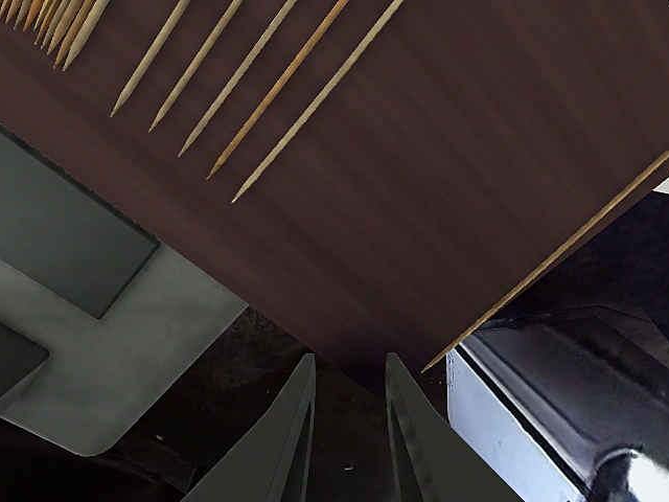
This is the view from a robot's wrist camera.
In this image, the surface at 476,346 is behind the bamboo stick seen at 153,49 by roughly 0.373 meters.
In this image, the surface at 118,258 is behind the tan stick seen at 497,306 by roughly 0.163 meters.
In this image, the surface at 92,321 is behind the surface at 258,167 by roughly 0.241 meters.
